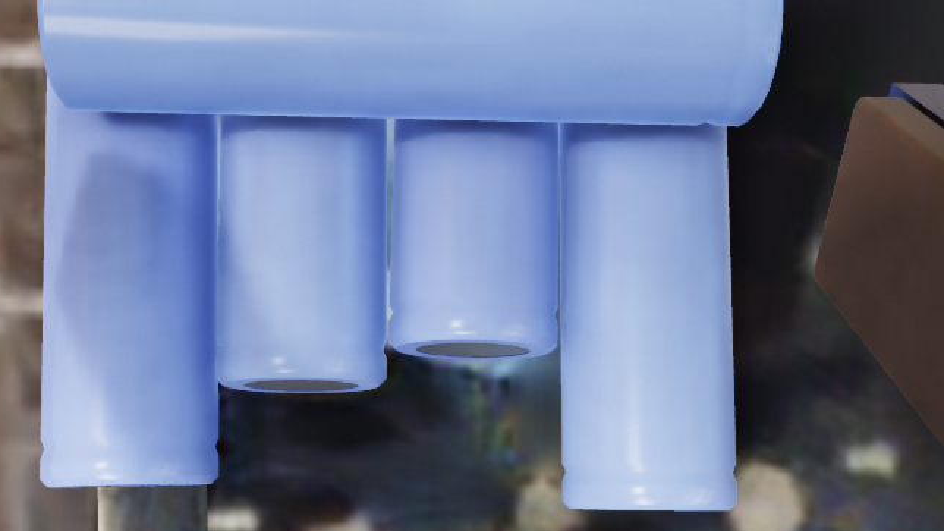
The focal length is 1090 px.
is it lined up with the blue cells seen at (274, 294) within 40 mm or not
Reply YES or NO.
YES
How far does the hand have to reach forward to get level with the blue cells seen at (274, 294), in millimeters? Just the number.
21
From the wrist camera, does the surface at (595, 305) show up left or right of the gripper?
right
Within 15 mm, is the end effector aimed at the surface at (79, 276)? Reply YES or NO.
NO
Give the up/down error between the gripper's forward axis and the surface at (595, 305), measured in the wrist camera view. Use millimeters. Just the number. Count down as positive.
24
